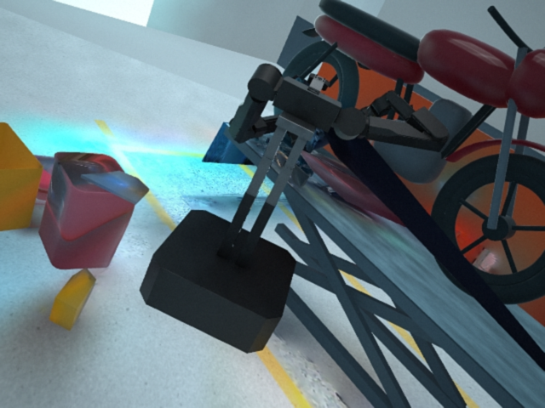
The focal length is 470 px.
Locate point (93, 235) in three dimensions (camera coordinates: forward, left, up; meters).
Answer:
(2.029, 0.775, -0.138)

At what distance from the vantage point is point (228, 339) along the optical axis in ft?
6.572

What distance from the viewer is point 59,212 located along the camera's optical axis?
200.0 centimetres

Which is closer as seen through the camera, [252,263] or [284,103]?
[284,103]

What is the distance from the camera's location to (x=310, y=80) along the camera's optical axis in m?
2.023

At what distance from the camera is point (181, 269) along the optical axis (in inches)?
77.61

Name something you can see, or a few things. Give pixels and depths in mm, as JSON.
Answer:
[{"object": "small yellow block", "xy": [65, 299], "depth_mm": 1758}]

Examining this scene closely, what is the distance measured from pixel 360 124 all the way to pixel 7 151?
65.89 inches

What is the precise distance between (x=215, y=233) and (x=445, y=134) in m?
1.152

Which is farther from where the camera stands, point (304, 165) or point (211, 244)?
point (304, 165)

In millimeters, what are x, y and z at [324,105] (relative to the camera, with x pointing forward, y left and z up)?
(1910, -213, 400)

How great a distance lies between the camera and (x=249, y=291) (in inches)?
80.32

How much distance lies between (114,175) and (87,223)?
0.783 ft

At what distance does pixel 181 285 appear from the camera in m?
1.938

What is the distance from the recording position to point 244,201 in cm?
203.5

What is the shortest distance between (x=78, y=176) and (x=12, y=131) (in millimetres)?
479

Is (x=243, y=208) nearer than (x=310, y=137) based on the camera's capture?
No

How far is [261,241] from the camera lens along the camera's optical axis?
243.8 centimetres
